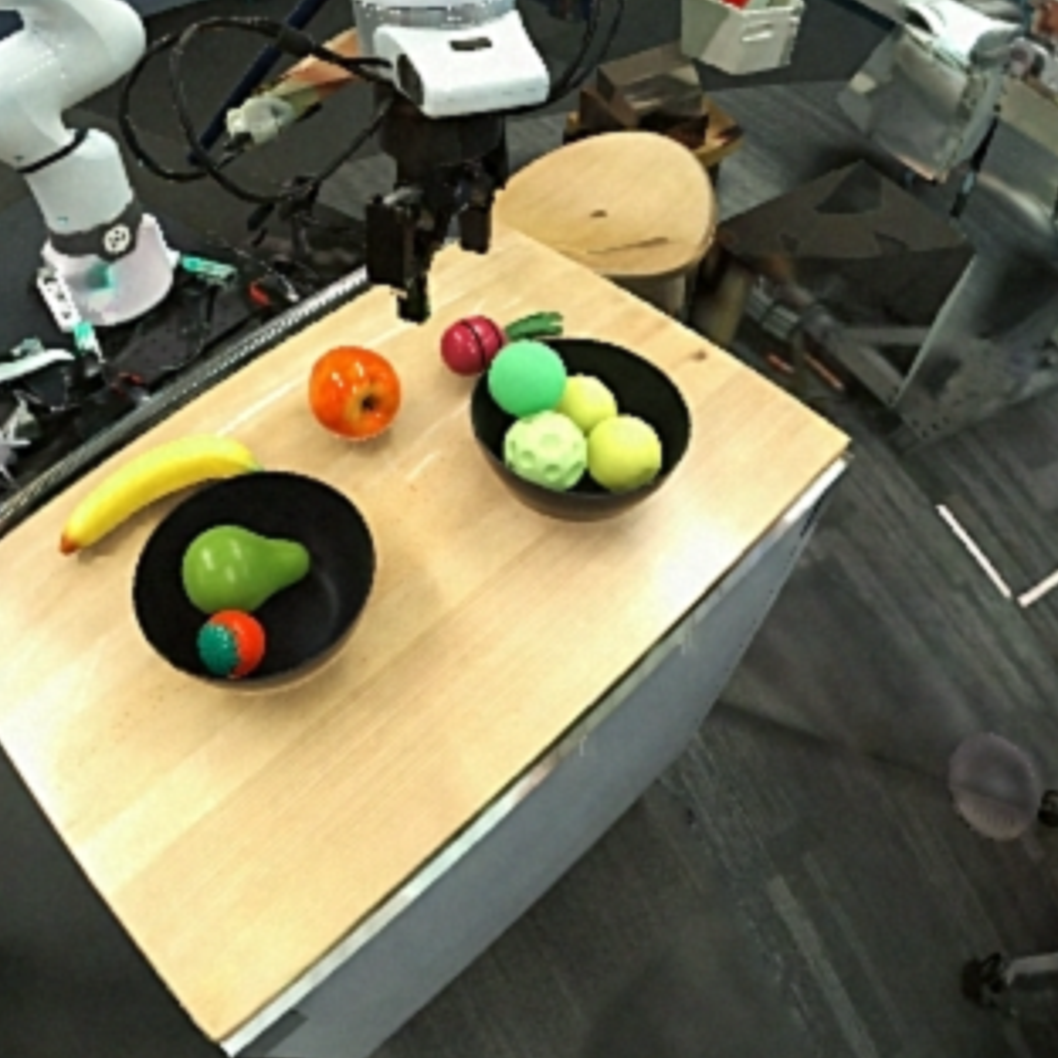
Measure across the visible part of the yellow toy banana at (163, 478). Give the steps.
Real size: about 15.7 cm
Edges: (68, 520), (244, 444)
Apparent size = sqrt((244 - 68)^2 + (520 - 444)^2) = 192 px
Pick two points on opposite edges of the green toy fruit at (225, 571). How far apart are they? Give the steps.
Real size: about 7.4 cm
Edges: (183, 560), (282, 586)
Apparent size = sqrt((282 - 183)^2 + (586 - 560)^2) = 102 px
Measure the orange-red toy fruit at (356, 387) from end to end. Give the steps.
Real size: about 7.6 cm
Edges: (356, 345), (356, 439)
Apparent size = 439 - 345 = 94 px
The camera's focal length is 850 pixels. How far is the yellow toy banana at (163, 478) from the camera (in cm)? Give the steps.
Depth = focal length * real size / apparent size = 850 * 15.7 / 192 = 69.5 cm
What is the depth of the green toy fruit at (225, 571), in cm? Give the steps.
Depth = focal length * real size / apparent size = 850 * 7.4 / 102 = 61.7 cm
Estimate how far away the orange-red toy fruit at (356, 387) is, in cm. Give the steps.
Depth = focal length * real size / apparent size = 850 * 7.6 / 94 = 68.7 cm
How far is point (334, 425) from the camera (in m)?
0.653
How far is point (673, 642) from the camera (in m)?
0.610
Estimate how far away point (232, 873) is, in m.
0.528
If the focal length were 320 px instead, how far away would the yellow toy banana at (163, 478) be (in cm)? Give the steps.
Depth = focal length * real size / apparent size = 320 * 15.7 / 192 = 26.2 cm
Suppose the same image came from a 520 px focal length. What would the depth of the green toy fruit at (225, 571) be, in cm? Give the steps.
Depth = focal length * real size / apparent size = 520 * 7.4 / 102 = 37.7 cm
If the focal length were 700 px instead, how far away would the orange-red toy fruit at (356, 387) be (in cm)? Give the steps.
Depth = focal length * real size / apparent size = 700 * 7.6 / 94 = 56.6 cm
